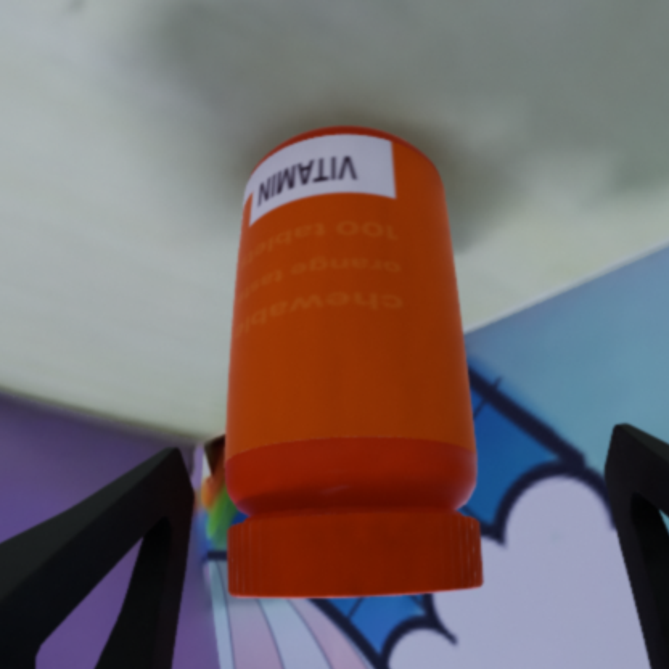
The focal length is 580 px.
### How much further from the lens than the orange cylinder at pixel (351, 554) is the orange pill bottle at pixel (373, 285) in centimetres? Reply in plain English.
The gap is 2.1 centimeters.

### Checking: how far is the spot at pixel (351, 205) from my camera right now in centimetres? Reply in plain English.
Its depth is about 11.8 centimeters.

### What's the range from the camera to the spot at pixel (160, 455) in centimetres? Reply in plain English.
Roughly 10.8 centimeters from the viewpoint.

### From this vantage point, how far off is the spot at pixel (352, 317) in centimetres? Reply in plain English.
Estimated at 10.6 centimeters.

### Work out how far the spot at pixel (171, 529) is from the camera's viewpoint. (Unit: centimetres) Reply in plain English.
Roughly 10.6 centimeters.

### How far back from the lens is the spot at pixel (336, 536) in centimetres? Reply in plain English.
Depth: 9.1 centimeters.

